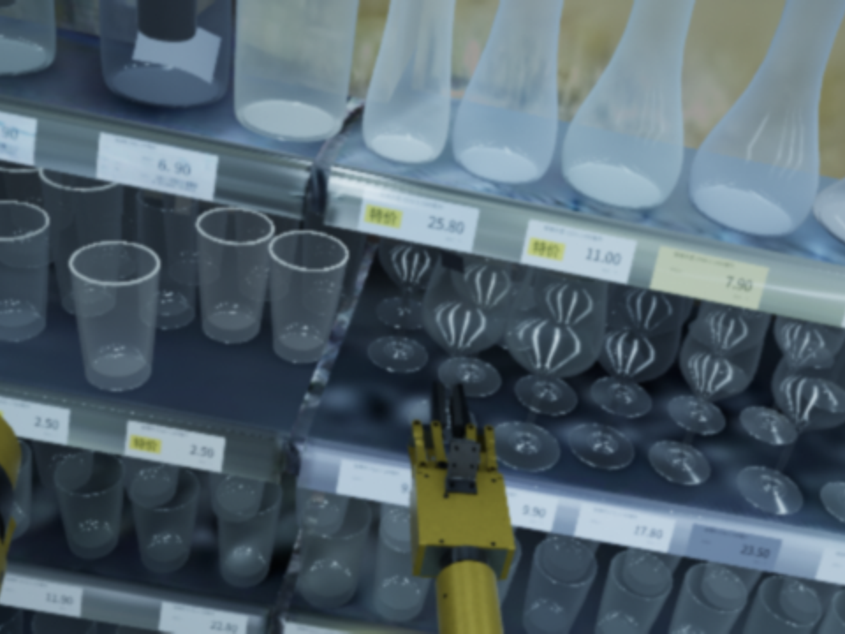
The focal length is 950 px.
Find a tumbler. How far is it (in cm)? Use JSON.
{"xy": [648, 576], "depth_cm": 111.5}
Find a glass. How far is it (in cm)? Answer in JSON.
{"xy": [323, 569], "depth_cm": 104.5}
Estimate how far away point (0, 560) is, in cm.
44.6
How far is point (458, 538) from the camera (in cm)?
79.8
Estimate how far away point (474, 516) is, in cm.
82.3
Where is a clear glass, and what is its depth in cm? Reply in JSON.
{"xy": [307, 258], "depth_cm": 103.7}
